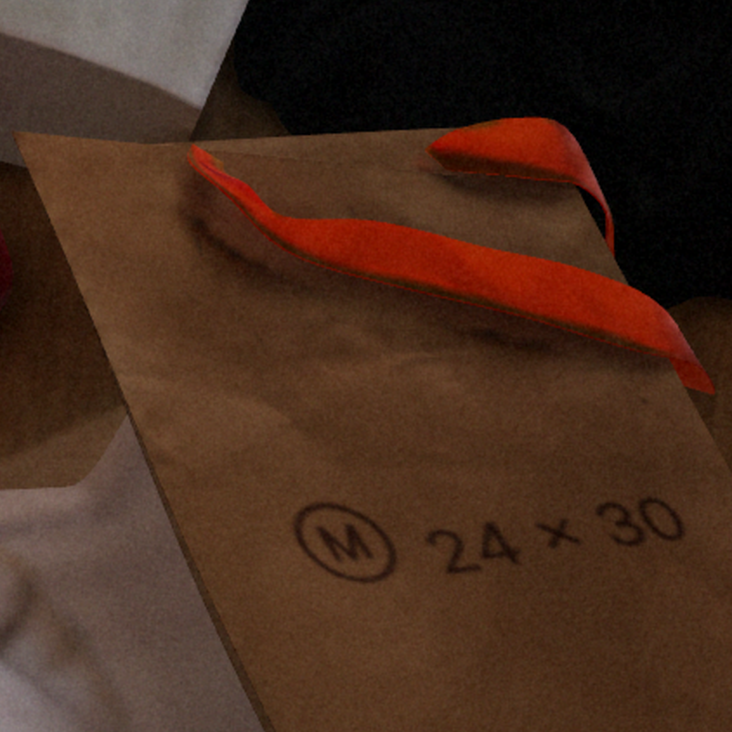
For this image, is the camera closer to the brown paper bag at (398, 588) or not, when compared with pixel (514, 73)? Yes
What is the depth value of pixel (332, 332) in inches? 31.3 inches
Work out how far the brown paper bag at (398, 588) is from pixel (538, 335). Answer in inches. 4.7 inches
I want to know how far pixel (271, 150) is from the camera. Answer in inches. 33.1 inches
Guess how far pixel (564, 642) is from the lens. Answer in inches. 29.8 inches
